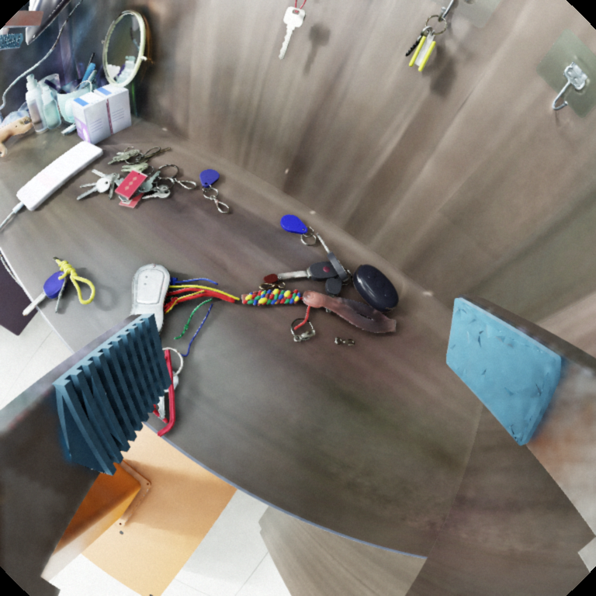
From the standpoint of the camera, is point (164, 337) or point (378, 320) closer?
point (164, 337)

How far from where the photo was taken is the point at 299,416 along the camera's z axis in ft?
0.875

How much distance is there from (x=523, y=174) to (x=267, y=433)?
0.377 meters

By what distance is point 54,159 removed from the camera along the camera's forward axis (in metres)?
0.312

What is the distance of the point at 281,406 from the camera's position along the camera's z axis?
0.267 metres

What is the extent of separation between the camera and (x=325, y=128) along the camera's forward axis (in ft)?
0.949

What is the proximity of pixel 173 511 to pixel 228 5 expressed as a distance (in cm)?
99.5

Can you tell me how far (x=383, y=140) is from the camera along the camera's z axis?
0.266 m

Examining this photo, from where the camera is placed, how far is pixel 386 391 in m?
0.305

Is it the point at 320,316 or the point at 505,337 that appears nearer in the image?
the point at 505,337

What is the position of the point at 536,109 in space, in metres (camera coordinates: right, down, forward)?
(0.224, -0.176, 0.145)

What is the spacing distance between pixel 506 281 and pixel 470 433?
0.220m

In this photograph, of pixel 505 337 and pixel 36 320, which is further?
pixel 36 320

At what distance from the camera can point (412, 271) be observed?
38.5cm

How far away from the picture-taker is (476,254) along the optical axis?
0.303 meters

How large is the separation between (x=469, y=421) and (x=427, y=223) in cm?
28.4

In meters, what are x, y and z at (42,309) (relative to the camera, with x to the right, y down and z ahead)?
(-0.299, 0.013, 0.225)
